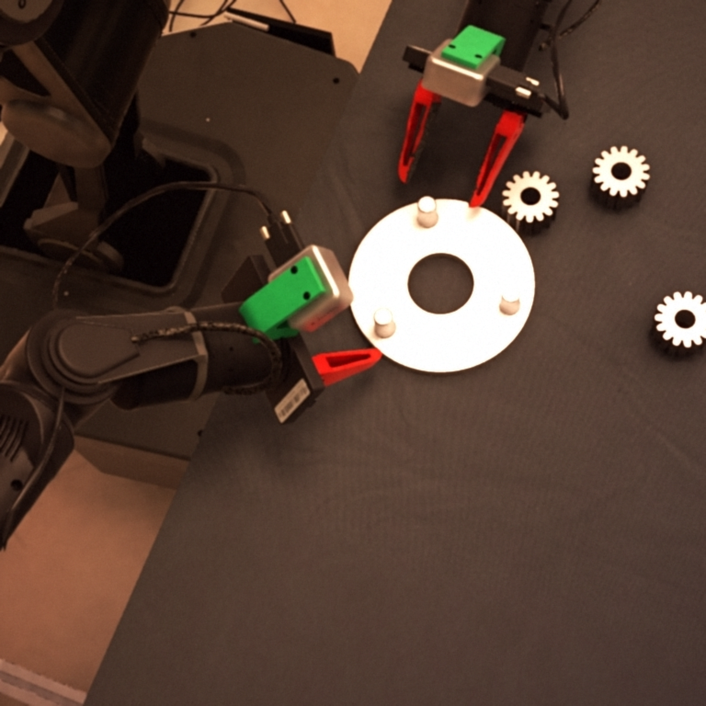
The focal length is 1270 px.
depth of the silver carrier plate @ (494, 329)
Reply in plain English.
It's roughly 93.3 cm from the lens.
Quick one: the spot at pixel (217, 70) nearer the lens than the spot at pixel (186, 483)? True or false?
false
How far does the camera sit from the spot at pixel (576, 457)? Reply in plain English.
Somewhere near 90.6 cm.
